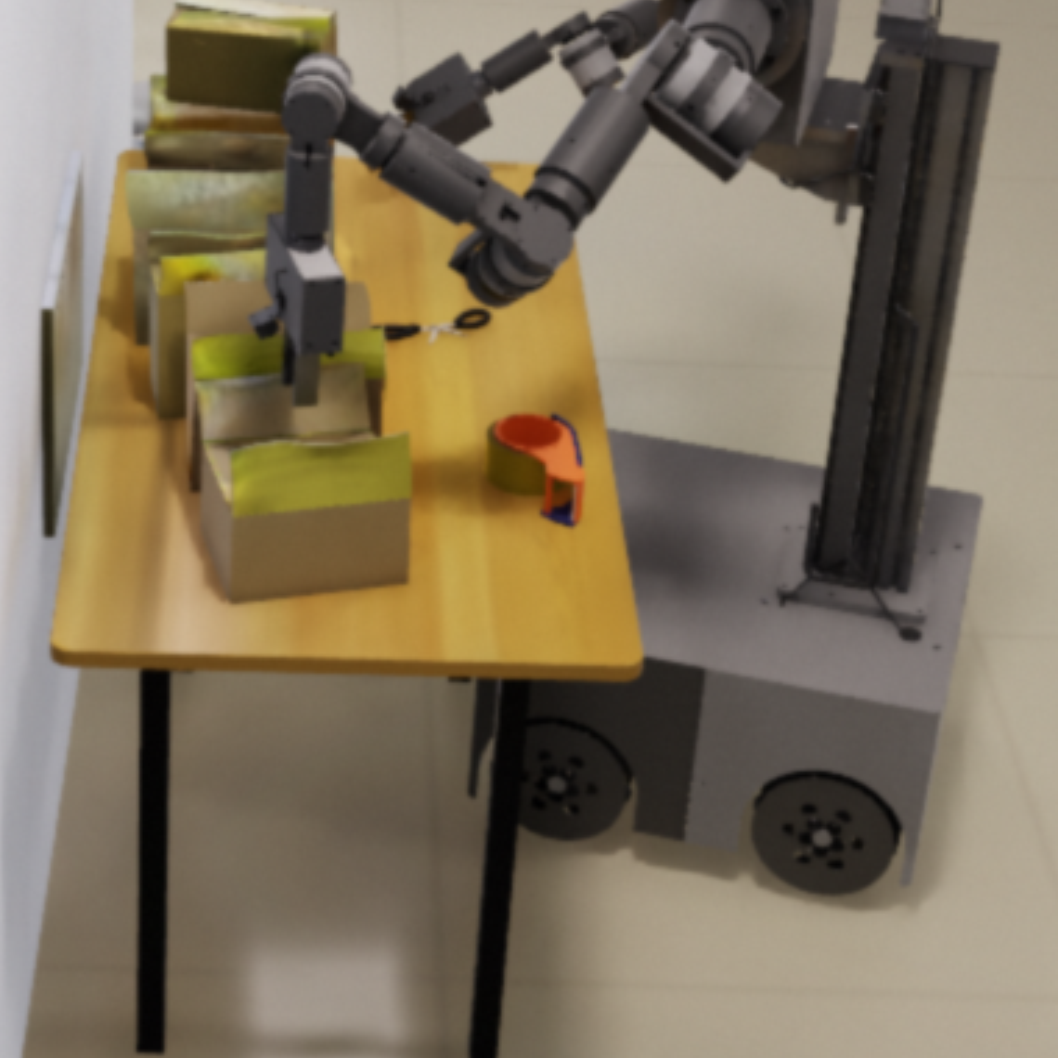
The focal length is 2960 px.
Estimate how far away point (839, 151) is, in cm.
347.7
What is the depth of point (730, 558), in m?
3.847
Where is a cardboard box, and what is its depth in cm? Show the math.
Pixel: (212, 45)
Edges: (241, 111), (255, 0)
Size in pixels = sqrt((255 - 241)**2 + (111 - 0)**2) = 112 px
Physical size ~ 14.9 cm
Distance = focal length * physical size / size in pixels = 2960 * 14.9 / 112 = 393.8 cm
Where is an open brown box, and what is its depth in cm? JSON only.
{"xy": [288, 480], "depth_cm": 298.7}
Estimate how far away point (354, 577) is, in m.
3.056
